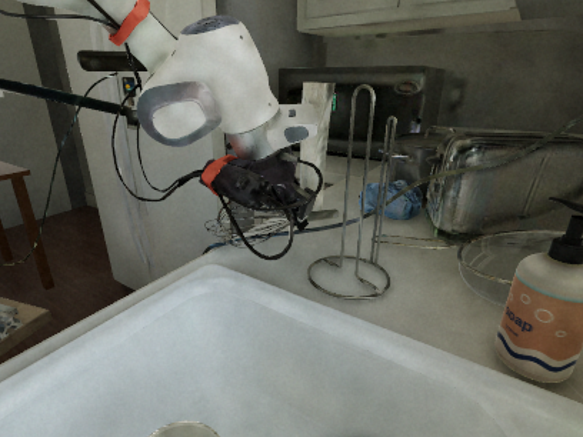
Which is further off, point column 536, row 203 or the soap bottle located at column 536, row 322? Answer in a sentence. Answer: For point column 536, row 203 versus the soap bottle located at column 536, row 322, the deeper object is point column 536, row 203.
Which is further off, point column 296, row 127 or point column 432, row 276? Answer in a sentence. Answer: For point column 296, row 127 versus point column 432, row 276, the deeper object is point column 432, row 276.
Which is further off, point column 347, row 9 or point column 337, row 207? Answer in a sentence. Answer: For point column 347, row 9 versus point column 337, row 207, the deeper object is point column 347, row 9.
Which is further off, point column 320, row 17 or point column 93, row 316? Answer in a sentence. Answer: For point column 320, row 17 versus point column 93, row 316, the deeper object is point column 320, row 17.
what's the real distance point column 93, row 316 to the soap bottle located at column 536, row 322
Answer in a sentence. Answer: The vector from point column 93, row 316 to the soap bottle located at column 536, row 322 has a length of 0.505 metres.
